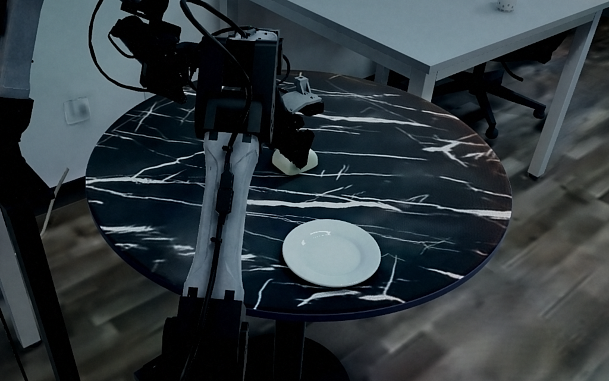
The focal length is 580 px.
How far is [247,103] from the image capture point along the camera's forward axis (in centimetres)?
64.2

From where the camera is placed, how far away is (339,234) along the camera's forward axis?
0.96 meters

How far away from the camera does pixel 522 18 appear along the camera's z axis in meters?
1.78

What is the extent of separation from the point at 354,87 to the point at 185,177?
0.54 metres

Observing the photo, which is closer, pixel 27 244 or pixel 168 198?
pixel 168 198

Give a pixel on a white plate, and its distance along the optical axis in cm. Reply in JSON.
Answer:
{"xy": [303, 249], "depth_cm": 92.9}

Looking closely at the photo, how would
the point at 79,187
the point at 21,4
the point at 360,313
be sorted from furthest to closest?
the point at 79,187 > the point at 21,4 > the point at 360,313

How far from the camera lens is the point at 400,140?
122.9 centimetres

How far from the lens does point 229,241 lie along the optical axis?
0.64 meters

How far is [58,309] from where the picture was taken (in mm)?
1237

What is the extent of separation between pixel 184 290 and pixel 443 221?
544 mm

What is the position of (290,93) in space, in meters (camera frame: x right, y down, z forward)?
(-0.026, -0.178, 1.066)

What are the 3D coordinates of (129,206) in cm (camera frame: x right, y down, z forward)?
(-29.9, 2.8, 99.5)

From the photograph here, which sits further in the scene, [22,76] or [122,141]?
[122,141]

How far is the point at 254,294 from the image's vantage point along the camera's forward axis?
0.85m

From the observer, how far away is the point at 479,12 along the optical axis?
1804 mm

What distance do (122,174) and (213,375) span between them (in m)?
0.55

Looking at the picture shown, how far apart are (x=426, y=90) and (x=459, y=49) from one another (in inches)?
5.55
